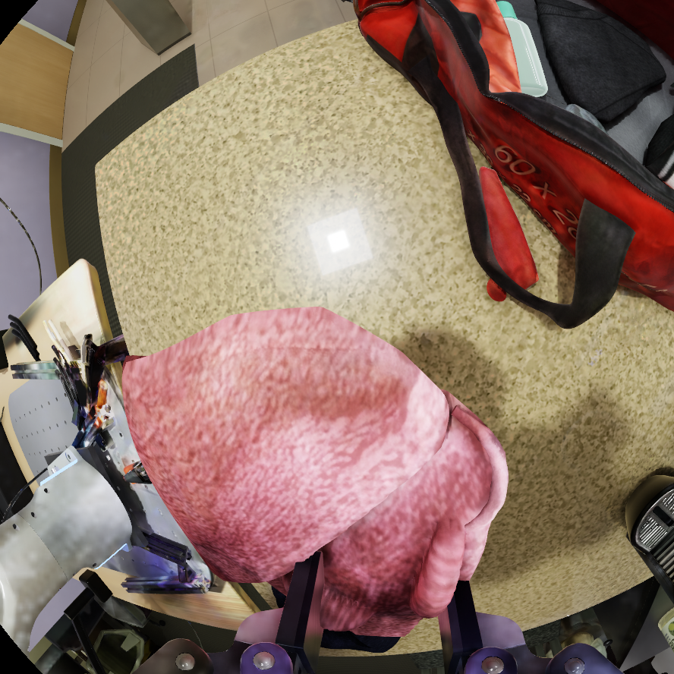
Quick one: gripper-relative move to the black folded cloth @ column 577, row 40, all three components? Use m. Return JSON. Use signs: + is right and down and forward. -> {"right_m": 0.183, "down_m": -0.333, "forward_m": 0.164}
